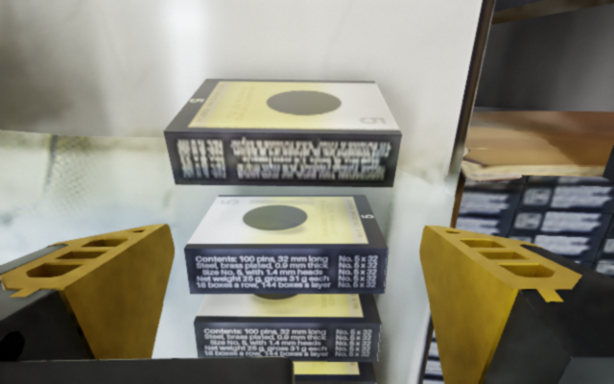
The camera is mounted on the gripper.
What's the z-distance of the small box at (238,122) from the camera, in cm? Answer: Roughly 10.6 centimetres
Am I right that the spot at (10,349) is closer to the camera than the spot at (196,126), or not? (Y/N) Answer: Y
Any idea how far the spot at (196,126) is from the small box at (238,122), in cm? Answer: Roughly 1.2 centimetres
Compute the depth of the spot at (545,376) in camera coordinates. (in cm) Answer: Roughly 6.8 centimetres
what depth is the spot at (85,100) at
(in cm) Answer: Roughly 15.0 centimetres
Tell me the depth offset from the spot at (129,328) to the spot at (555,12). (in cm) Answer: Roughly 17.0 centimetres
